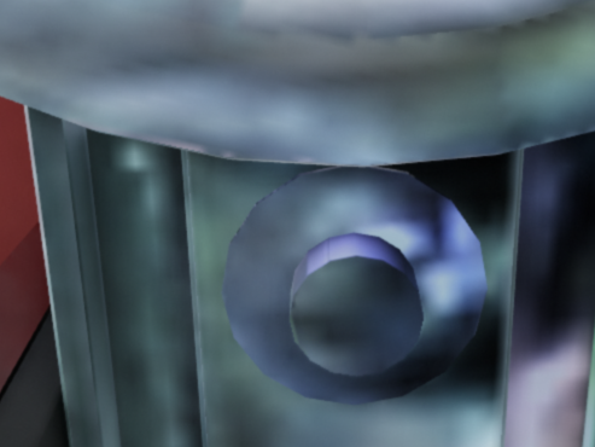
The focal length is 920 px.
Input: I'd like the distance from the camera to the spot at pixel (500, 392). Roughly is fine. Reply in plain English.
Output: The spot at pixel (500, 392) is at a depth of 2 inches.
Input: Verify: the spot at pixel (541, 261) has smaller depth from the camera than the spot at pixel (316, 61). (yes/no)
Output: no
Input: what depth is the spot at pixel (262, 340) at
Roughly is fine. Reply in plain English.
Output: The spot at pixel (262, 340) has a depth from the camera of 2 inches.
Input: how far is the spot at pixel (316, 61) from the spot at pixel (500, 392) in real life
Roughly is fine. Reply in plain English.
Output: Measured point to point, the spot at pixel (500, 392) and the spot at pixel (316, 61) are 1 inch apart.
